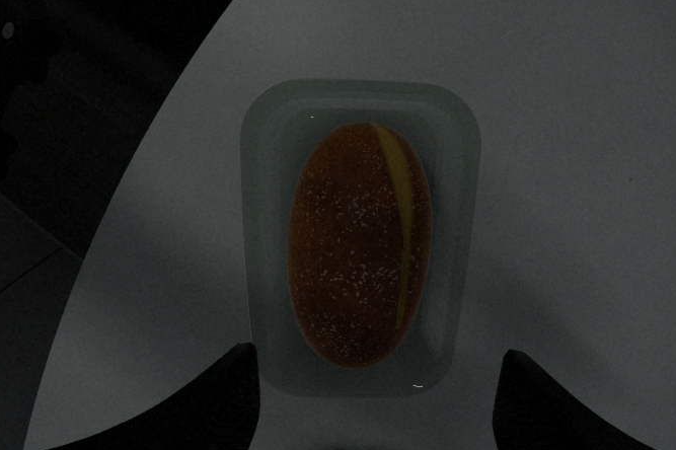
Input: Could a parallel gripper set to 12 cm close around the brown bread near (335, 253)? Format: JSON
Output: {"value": true}
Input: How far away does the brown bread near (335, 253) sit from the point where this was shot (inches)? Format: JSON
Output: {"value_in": 6.8}
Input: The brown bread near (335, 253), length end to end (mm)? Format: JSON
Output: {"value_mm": 109}
